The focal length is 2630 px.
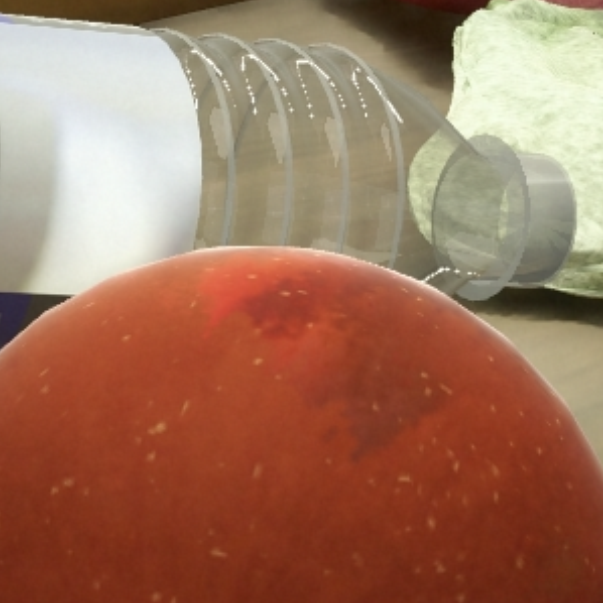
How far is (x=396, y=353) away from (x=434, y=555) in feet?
0.07

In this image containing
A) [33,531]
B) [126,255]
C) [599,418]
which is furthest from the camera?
[599,418]

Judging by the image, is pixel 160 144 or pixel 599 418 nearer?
pixel 160 144

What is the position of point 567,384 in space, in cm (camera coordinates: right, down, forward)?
(5.4, 1.7, 53.7)

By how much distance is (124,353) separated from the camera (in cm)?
26.9

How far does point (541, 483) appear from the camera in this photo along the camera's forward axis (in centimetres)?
27.1

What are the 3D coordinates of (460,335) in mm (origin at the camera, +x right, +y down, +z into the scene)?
(17, 4, 279)

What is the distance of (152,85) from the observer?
46.5cm

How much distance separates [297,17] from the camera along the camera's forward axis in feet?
2.85

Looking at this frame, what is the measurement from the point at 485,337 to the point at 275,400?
0.103ft

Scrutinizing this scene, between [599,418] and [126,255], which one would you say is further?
[599,418]

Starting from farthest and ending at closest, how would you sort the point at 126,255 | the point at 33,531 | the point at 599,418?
the point at 599,418 → the point at 126,255 → the point at 33,531

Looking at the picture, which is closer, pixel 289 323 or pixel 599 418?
pixel 289 323

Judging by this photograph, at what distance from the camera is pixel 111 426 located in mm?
263

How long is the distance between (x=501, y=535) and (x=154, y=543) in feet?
0.12

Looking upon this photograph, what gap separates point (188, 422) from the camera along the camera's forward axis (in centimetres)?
26.1

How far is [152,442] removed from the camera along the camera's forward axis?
26.0cm

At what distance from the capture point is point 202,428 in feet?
0.85

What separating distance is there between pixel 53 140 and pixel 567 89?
0.20 metres

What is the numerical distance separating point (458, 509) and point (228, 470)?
2.3cm

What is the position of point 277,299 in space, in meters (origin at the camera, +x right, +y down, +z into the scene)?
(-0.003, 0.000, 0.273)

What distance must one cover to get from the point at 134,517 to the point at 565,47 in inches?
18.52

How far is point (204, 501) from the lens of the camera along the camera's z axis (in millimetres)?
256
